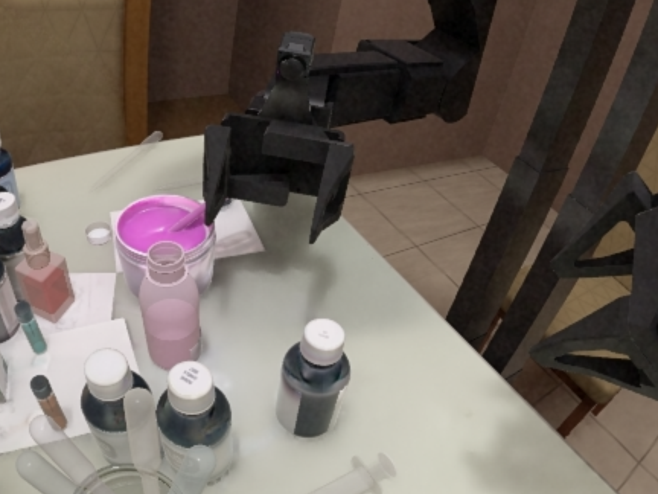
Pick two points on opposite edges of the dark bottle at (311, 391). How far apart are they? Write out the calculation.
Physical size ≈ 4.6 cm
Edges: (278, 385), (343, 398)
Size in the image = √((343 − 278)² + (398 − 385)²) = 66 px
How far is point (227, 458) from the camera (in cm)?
29.4
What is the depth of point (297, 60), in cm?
34.0
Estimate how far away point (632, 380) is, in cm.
20.7
